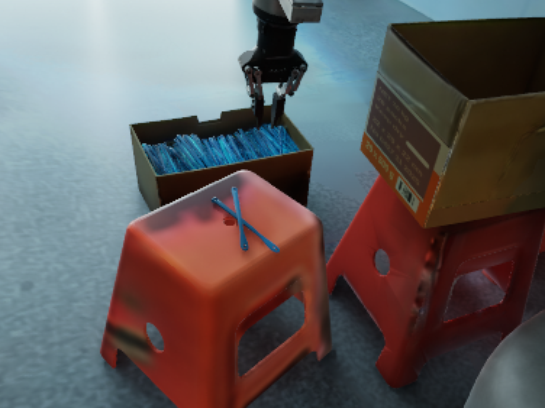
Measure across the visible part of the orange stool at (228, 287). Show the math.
Real size ≈ 36.1 cm
Endpoints: (137, 365), (315, 215)
Apparent size = √((315 − 137)² + (365 − 215)²) = 233 px
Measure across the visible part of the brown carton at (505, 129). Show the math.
Real size ≈ 32.0 cm
Endpoints: (500, 19), (509, 213)
Apparent size = √((509 − 500)² + (213 − 19)²) = 194 px
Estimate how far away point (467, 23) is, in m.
0.859
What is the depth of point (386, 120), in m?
0.839
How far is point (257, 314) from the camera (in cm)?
79.0
